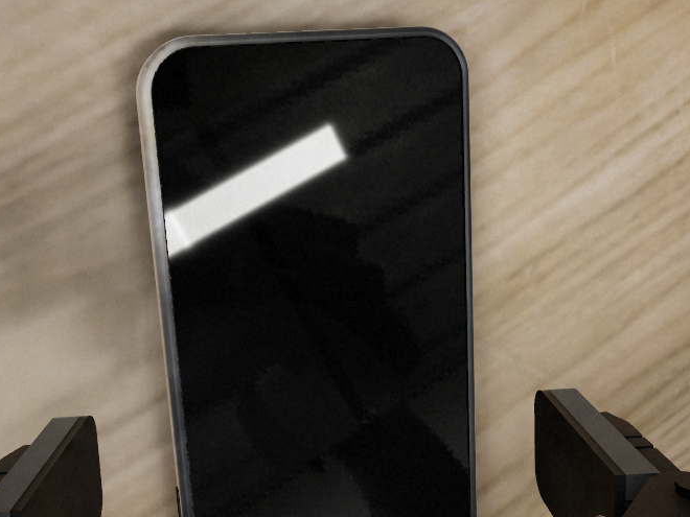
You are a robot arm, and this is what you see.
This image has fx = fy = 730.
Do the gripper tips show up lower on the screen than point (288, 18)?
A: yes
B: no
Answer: A
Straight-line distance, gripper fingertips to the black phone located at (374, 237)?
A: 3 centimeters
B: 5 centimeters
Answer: B
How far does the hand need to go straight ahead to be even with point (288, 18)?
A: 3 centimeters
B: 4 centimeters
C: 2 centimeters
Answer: B
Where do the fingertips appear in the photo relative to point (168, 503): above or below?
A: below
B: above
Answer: B
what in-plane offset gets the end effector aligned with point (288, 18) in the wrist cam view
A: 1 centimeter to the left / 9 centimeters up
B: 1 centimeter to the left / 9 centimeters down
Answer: A
